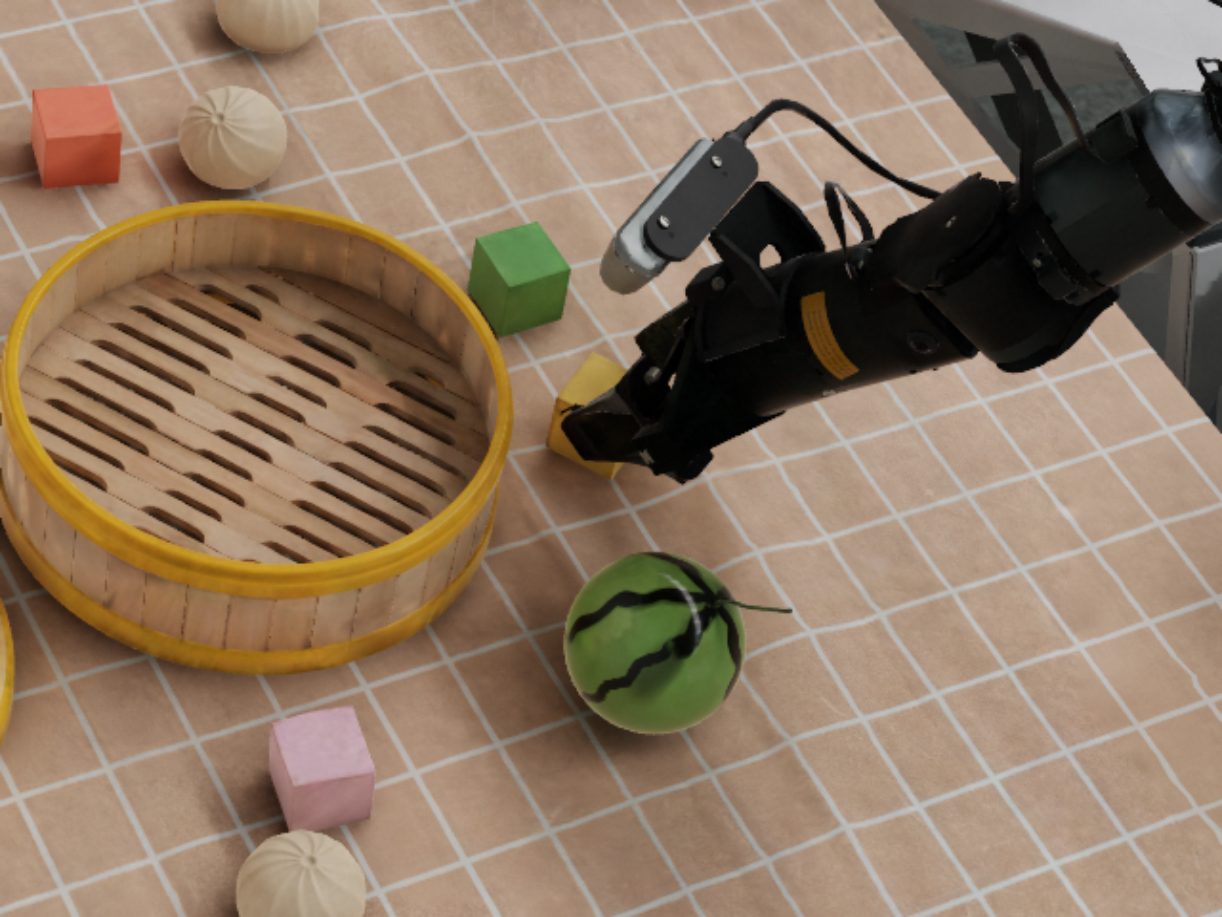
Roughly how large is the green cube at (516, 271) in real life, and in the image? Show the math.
Real size ≈ 4.9 cm
Endpoints: (504, 229), (534, 328)
Size in pixels = √((534 - 504)² + (328 - 229)²) = 103 px
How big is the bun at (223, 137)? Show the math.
Real size ≈ 5.1 cm
Endpoints: (179, 137), (285, 137)
Size in pixels = 285 - 179 = 106 px
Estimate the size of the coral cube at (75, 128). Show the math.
Real size ≈ 4.7 cm
Endpoints: (72, 86), (80, 184)
Size in pixels = √((80 - 72)² + (184 - 86)²) = 98 px
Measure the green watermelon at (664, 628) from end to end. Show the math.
Real size ≈ 7.6 cm
Endpoints: (600, 716), (709, 569)
Size in pixels = √((709 - 600)² + (716 - 569)²) = 183 px
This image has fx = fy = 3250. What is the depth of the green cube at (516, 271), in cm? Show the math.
Depth = focal length × real size / size in pixels = 3250 × 4.9 / 103 = 154.6 cm
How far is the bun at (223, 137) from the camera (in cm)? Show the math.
Depth = focal length × real size / size in pixels = 3250 × 5.1 / 106 = 156.4 cm
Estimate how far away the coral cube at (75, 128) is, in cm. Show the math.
Depth = focal length × real size / size in pixels = 3250 × 4.7 / 98 = 155.9 cm
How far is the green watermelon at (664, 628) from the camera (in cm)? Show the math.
Depth = focal length × real size / size in pixels = 3250 × 7.6 / 183 = 135.0 cm
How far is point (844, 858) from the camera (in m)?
1.358
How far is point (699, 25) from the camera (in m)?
1.700
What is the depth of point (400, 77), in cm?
162.9
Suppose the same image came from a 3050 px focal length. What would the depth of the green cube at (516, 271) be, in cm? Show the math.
Depth = focal length × real size / size in pixels = 3050 × 4.9 / 103 = 145.1 cm
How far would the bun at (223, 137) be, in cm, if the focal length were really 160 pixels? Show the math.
Depth = focal length × real size / size in pixels = 160 × 5.1 / 106 = 7.7 cm
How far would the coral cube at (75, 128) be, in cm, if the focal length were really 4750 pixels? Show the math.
Depth = focal length × real size / size in pixels = 4750 × 4.7 / 98 = 227.8 cm
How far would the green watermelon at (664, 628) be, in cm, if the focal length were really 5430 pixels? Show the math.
Depth = focal length × real size / size in pixels = 5430 × 7.6 / 183 = 225.5 cm
